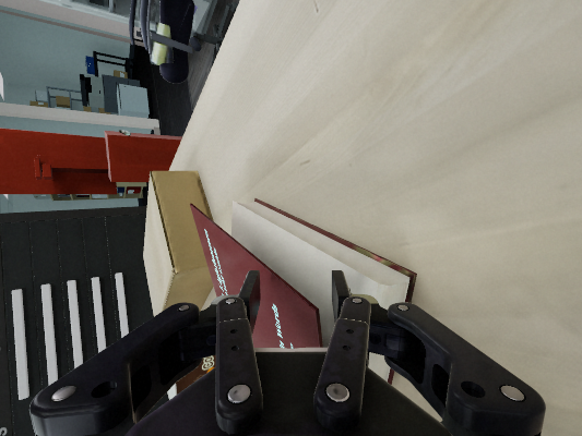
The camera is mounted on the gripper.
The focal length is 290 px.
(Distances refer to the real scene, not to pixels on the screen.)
**Question:** how far between the spot at (474, 285) and the spot at (342, 81)
**Answer:** 182 mm

**Question:** Determine whether the spot at (277, 5) is positioned farther from the camera than the spot at (474, 285). Write 1 for yes and 0 for no.
**Answer:** 1

**Question:** Need depth of the spot at (372, 364) from the camera.
**Answer:** 200 mm

**Question:** How far off is the spot at (508, 337) from whoever took this picture?
**Answer:** 149 mm

